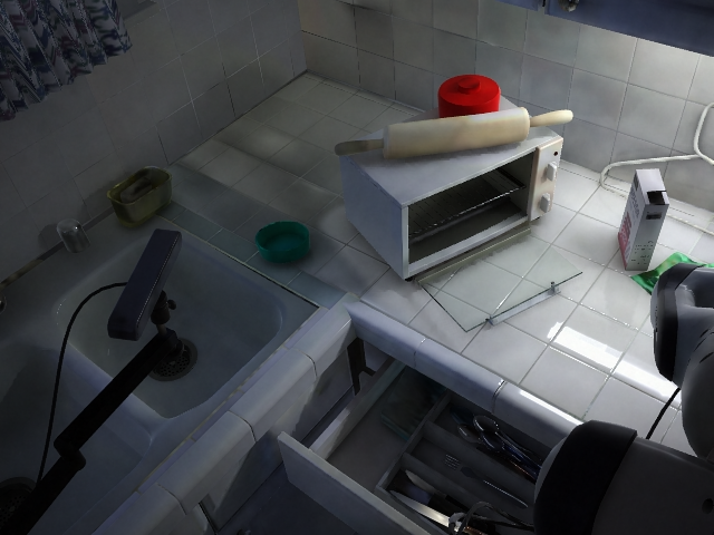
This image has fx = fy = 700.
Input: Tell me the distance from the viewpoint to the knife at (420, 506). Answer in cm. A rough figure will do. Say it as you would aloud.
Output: One hundred seventeen centimetres
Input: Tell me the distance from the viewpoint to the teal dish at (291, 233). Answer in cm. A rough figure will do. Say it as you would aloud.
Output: One hundred forty-four centimetres
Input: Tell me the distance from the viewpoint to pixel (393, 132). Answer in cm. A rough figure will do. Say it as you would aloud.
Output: One hundred twenty-four centimetres
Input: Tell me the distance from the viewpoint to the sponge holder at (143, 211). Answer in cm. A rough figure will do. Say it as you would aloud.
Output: One hundred forty-nine centimetres
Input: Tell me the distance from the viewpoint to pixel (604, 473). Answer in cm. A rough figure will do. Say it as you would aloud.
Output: Forty-five centimetres
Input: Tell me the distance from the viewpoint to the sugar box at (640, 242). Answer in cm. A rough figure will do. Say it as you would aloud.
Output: One hundred twenty-five centimetres
